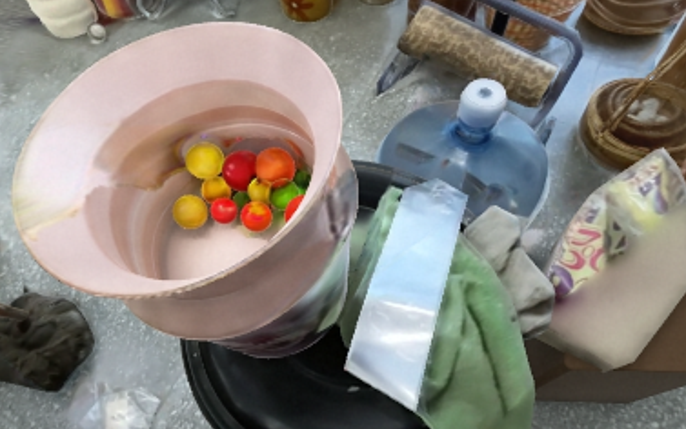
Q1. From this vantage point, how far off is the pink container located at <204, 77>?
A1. 28.1 cm

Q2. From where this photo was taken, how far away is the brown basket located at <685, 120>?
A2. 100.0 cm

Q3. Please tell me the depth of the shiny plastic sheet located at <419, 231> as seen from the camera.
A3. 36.7 cm

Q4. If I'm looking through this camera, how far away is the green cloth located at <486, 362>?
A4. 32.1 cm

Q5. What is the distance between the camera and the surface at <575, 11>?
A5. 117.2 cm

